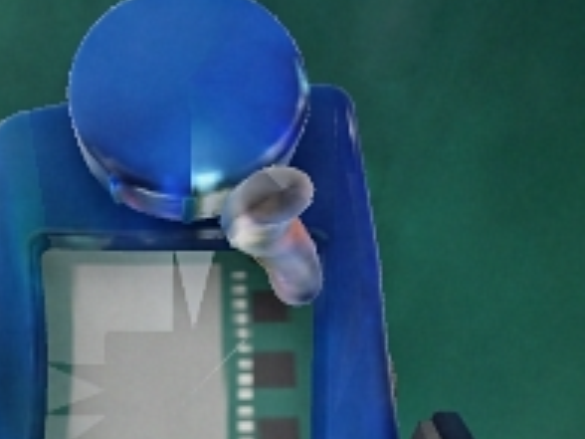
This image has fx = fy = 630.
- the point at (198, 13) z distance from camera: 10.8 cm
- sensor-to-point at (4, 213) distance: 10.1 cm
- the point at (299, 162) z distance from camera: 11.4 cm
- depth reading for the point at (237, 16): 10.9 cm
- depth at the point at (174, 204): 10.0 cm
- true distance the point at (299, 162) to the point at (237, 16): 2.7 cm
